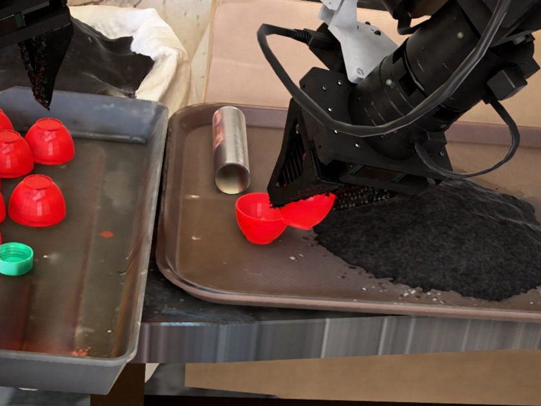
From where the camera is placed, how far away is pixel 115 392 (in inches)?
32.76

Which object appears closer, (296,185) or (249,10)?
(296,185)

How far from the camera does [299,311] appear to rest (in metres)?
0.750

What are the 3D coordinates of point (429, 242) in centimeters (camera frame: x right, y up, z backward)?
(11.8, -2.9, -81.3)

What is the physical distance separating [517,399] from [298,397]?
9.67 inches

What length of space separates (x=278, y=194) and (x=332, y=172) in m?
0.060

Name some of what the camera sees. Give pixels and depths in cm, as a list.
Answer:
- red container (43, 143): 88.2 cm
- metal tube (230, 124): 92.6 cm

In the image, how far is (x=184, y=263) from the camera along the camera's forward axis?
0.782 m

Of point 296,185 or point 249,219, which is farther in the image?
point 249,219

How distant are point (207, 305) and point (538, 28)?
0.297 metres

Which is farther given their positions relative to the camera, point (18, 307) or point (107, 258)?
point (107, 258)

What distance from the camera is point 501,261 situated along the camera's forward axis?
80.9 centimetres

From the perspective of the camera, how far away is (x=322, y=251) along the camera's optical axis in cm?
81.5

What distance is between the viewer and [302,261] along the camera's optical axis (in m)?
0.801

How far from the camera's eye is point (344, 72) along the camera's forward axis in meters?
0.736

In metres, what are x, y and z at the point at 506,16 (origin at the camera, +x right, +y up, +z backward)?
(0.122, 0.096, -0.569)

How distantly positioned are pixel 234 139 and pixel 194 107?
0.310 feet

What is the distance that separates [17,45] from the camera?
3.475ft
